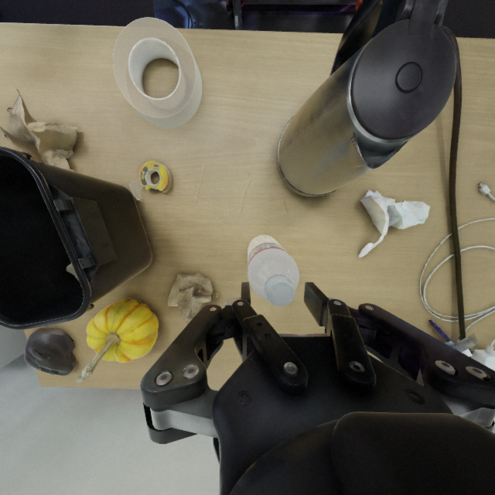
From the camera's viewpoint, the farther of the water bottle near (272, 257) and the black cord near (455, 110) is the black cord.
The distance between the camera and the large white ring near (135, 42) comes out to 10 in.
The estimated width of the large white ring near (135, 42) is 5 in.
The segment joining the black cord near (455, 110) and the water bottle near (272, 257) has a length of 16 in.
